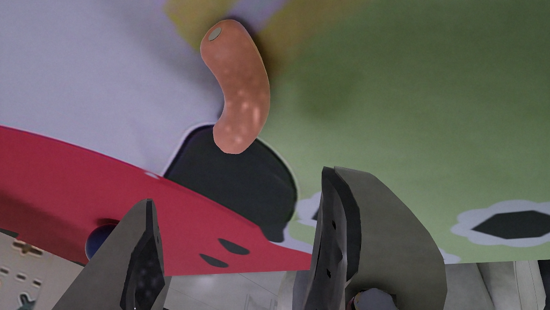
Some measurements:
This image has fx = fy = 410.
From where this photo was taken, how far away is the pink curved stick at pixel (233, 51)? 140 millimetres
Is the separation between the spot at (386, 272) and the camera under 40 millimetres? no
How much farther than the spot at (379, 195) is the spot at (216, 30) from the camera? 56 millimetres
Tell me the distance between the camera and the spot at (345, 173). 94 millimetres
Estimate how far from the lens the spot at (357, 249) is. 80 millimetres
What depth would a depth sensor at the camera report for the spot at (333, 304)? 104 millimetres
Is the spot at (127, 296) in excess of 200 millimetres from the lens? no
